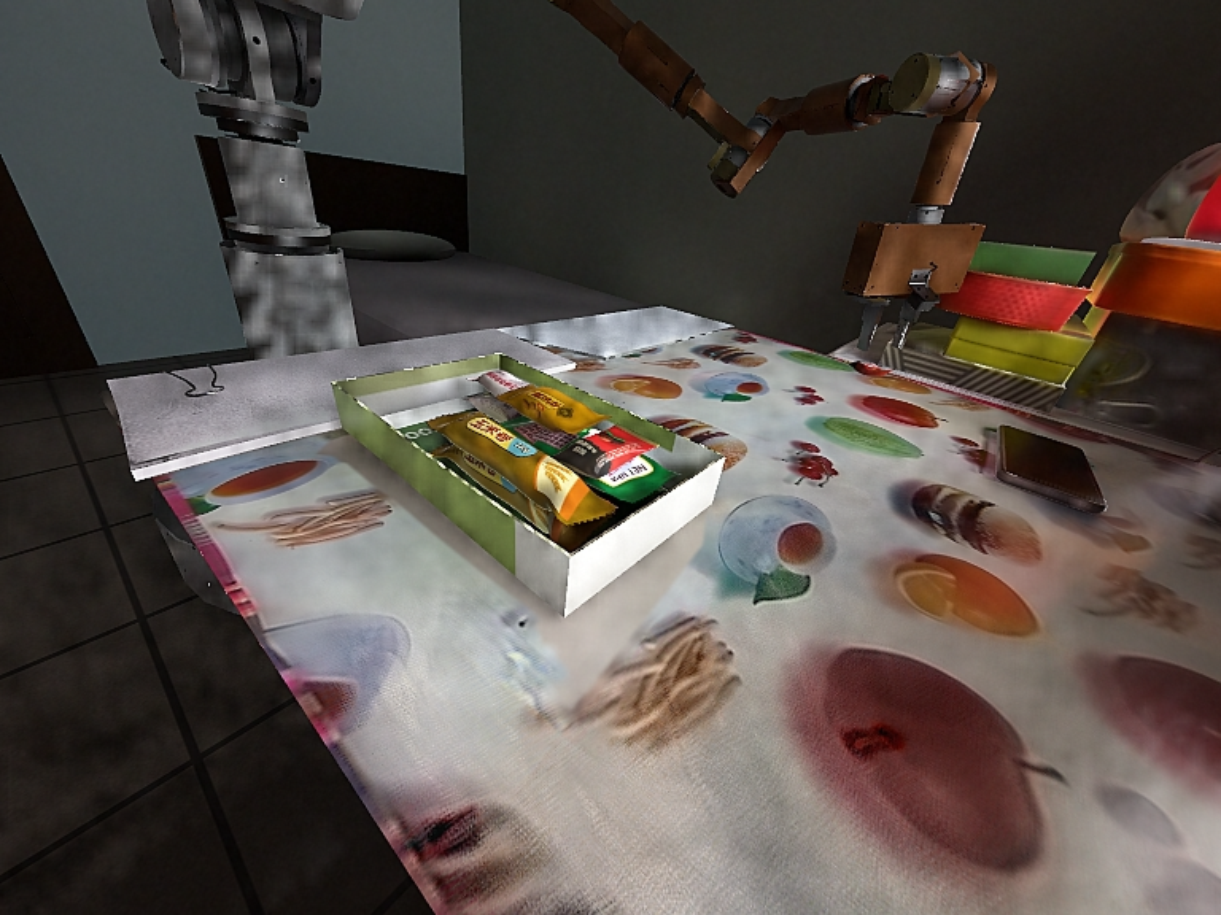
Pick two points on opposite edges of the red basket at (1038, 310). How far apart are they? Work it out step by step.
True size ≈ 6.0 cm
Edge pixels: (1010, 323), (1016, 278)
Size in the image = √((1016 - 1010)² + (323 - 278)²) = 45 px
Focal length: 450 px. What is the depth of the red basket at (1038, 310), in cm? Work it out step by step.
Depth = focal length · true size / size in the image = 450 · 6.0 / 45 = 60.0 cm
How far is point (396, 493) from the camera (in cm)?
28.9
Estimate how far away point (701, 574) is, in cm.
26.0
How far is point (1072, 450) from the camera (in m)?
0.48
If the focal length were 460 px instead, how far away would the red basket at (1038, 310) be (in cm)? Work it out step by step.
Depth = focal length · true size / size in the image = 460 · 6.0 / 45 = 61.3 cm
